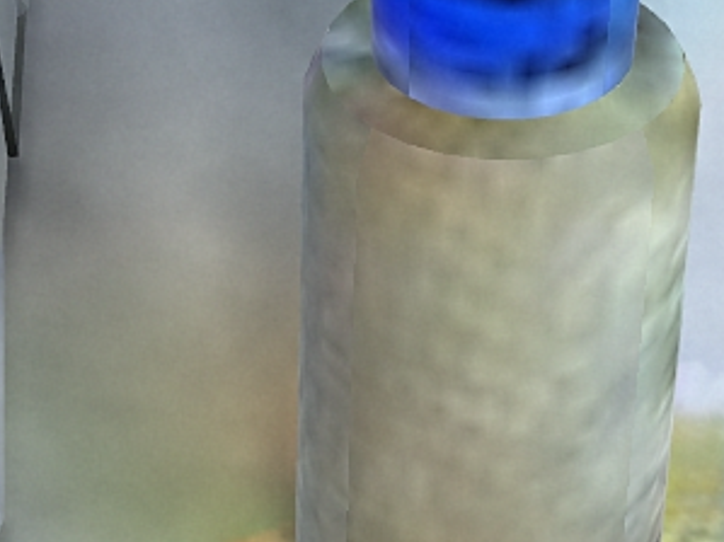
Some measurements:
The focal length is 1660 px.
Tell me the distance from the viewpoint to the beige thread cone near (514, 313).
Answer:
7.7 inches.
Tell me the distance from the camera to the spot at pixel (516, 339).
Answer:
7.7 inches.
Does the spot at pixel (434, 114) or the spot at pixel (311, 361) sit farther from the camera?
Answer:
The spot at pixel (311, 361).
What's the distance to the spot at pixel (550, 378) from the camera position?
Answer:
7.9 inches.
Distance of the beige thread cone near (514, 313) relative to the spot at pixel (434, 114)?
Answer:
1.0 inches.
